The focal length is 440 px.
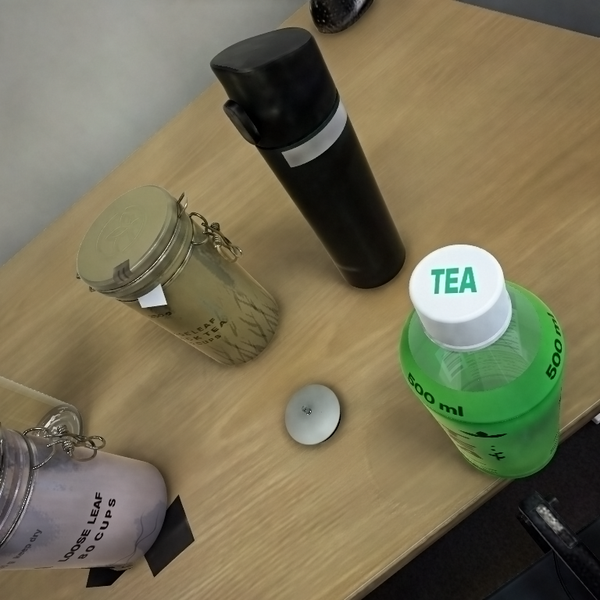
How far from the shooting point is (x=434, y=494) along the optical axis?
0.30m

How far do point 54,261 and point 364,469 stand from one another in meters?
0.61

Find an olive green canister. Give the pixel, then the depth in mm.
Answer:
(115, 251), 319 mm

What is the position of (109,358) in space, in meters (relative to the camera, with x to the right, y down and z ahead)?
(-0.230, 0.071, 0.529)

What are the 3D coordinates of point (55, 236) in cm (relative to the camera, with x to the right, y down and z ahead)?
(-41.6, -10.8, 74.4)

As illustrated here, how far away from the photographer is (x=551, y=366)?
16.5cm

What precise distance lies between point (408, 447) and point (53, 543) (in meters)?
0.26

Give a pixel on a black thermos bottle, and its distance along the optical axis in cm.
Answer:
(332, 196), 31.0 cm

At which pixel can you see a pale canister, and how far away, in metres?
[103, 521], 0.333 metres

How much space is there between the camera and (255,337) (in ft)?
1.35

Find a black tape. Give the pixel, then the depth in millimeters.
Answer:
(170, 536), 380 millimeters

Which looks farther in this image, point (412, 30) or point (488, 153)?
point (412, 30)

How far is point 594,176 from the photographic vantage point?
0.36 metres

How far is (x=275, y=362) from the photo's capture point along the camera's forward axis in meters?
0.42

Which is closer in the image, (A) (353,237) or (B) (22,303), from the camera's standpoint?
(A) (353,237)

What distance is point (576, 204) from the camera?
0.36 metres

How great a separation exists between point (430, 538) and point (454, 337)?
0.705 ft

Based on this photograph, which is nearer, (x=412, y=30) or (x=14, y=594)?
(x=14, y=594)

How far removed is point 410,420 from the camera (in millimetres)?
336

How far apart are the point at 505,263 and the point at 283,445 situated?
241mm

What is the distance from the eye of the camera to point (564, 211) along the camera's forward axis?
1.185 feet
